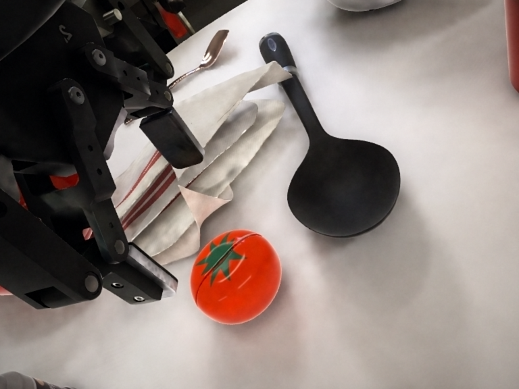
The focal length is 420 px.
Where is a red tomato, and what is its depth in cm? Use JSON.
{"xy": [241, 294], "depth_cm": 24.4}
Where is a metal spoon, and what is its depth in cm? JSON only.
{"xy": [215, 44], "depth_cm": 52.4}
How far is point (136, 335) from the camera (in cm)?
30.6
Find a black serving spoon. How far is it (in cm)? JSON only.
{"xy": [349, 194], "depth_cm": 29.8}
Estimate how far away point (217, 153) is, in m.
0.350
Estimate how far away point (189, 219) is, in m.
0.327
